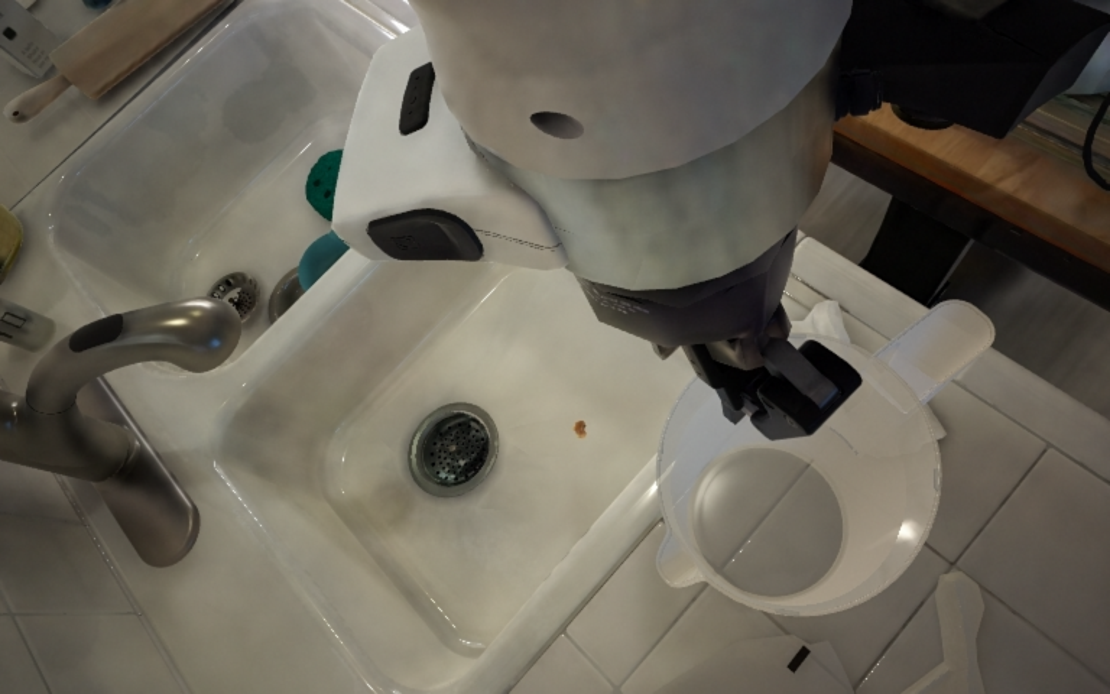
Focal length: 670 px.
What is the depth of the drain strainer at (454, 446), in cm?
80.4
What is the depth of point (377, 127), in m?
0.178
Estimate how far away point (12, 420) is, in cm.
51.6
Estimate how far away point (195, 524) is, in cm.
59.4
